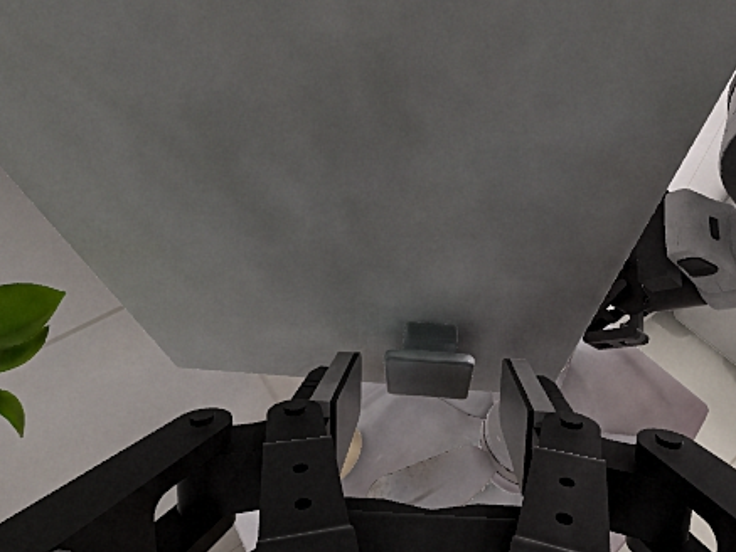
Query: From this vantage point, how far off is the spot at pixel column 197, row 544? Reply in plain English.
Result: 10.1 cm, roughly.
Query: hey which is further back, the hanging plant at column 19, row 323 or the spot at pixel column 103, row 473
Reply in plain English.
Result: The hanging plant at column 19, row 323 is the farther one.
Query: Checking: how far is the spot at pixel column 517, row 53 from my camera right now? Reply in plain English.
Result: Approximately 7.8 cm.
Query: What distance separates the spot at pixel column 266, row 465 from the camera? Reply in plain English.
Result: The depth is 8.2 cm.
Query: Depth ordering question: the spot at pixel column 592, row 135 in front of the spot at pixel column 226, row 212 relative to the camera?
Result: yes
Query: What's the depth of the spot at pixel column 312, row 167 in this frame? Reply in plain English.
Result: Close to 10.6 cm.
Query: Estimate the distance that separates the spot at pixel column 517, row 53 and the hanging plant at column 19, row 323. Reply in plain English.
Result: roughly 14.8 cm
